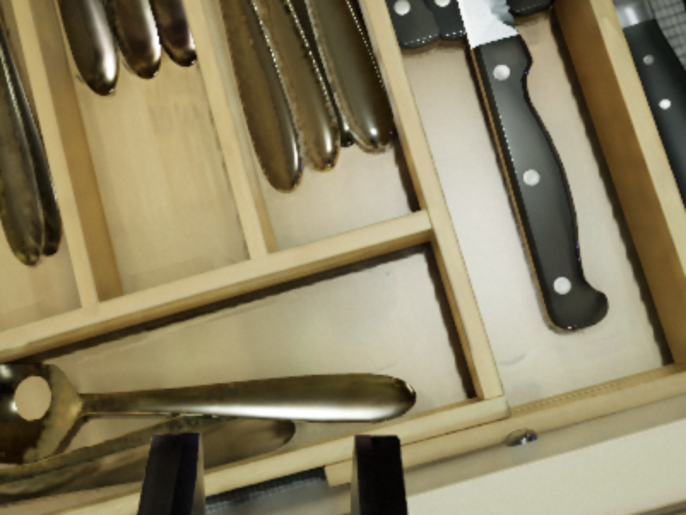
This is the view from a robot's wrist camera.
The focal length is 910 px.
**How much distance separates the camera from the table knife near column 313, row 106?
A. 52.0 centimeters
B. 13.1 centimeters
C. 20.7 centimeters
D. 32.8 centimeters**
D.

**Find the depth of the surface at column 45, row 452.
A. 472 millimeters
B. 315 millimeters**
B.

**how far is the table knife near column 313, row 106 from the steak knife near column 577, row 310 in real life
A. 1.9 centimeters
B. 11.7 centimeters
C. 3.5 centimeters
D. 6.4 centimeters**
B.

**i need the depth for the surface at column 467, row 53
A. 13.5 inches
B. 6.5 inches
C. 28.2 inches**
A.

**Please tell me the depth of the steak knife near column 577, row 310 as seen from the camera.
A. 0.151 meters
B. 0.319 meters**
B.

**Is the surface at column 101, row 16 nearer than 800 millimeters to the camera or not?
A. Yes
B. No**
A.

